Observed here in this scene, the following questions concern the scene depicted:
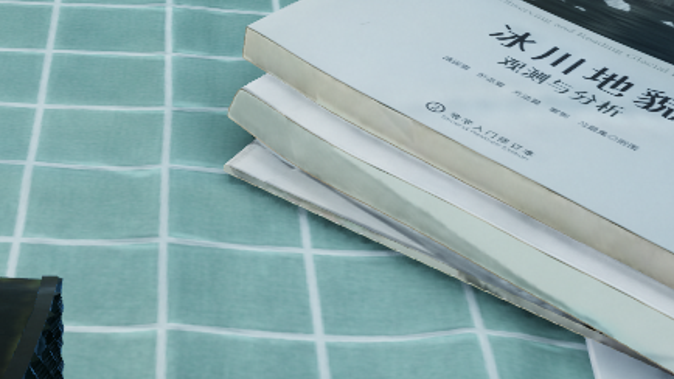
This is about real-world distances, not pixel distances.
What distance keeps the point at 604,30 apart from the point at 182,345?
210 mm

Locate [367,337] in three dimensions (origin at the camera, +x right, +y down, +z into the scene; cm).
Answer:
(0.9, 4.4, 36.0)

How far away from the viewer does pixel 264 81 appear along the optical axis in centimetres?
41.8

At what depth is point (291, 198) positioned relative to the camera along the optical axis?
0.401 m

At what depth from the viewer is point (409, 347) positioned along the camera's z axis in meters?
0.359

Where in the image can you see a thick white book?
(645, 319)

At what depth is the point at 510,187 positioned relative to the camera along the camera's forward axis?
1.237 ft

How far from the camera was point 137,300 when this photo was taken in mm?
357

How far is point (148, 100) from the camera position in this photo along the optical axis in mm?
443

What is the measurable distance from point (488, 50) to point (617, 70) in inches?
1.76

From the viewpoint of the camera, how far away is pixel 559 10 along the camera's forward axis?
0.466 meters

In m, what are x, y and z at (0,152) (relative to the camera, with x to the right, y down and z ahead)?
(-0.117, -0.012, 0.404)

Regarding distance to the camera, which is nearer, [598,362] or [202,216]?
[598,362]

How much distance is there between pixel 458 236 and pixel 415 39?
0.086 m

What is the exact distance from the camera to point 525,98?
0.411m

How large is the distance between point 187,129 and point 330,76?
6.0 centimetres
